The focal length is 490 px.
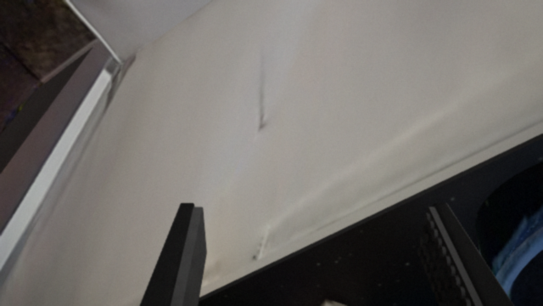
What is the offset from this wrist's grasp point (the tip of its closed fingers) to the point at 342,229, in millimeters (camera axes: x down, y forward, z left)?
(33, 165, -36)

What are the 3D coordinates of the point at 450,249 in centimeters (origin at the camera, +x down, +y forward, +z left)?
(2.8, 14.1, -5.2)

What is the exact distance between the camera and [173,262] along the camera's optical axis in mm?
135

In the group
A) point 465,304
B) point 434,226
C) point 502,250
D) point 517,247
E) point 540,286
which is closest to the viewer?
point 465,304

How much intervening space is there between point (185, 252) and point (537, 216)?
219 mm

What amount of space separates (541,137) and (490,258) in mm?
80

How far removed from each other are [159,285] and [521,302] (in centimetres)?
26.7

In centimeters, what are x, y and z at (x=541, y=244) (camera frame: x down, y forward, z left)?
(4.7, 24.9, -13.8)

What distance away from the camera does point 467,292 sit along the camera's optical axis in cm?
12.7

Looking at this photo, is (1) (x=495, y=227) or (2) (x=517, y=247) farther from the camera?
(1) (x=495, y=227)

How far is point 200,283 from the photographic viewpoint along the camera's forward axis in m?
0.15

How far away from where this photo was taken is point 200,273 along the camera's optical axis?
0.505 ft

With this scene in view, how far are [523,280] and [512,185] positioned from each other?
5.8 cm

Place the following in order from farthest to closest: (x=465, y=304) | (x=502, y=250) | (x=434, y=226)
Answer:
(x=502, y=250), (x=434, y=226), (x=465, y=304)

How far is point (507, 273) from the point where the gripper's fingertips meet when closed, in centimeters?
14.3

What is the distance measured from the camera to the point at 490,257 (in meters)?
0.29

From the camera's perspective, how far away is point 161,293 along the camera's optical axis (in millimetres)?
125

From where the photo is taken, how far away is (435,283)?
15.1cm

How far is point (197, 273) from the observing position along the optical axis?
0.482 feet

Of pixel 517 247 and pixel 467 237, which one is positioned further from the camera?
pixel 517 247

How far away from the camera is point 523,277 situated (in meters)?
0.30

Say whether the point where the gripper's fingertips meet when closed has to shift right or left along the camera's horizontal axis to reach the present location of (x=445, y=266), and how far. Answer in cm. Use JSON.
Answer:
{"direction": "right", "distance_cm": 3.7}

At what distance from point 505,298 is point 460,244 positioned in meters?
0.02

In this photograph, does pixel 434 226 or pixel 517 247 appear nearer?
pixel 434 226

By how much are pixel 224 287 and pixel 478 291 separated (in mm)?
266

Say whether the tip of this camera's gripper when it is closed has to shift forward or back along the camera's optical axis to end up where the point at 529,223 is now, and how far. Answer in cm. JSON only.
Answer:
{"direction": "forward", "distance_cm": 9.9}

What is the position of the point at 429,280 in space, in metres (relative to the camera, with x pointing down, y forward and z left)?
(0.040, 0.154, -0.050)
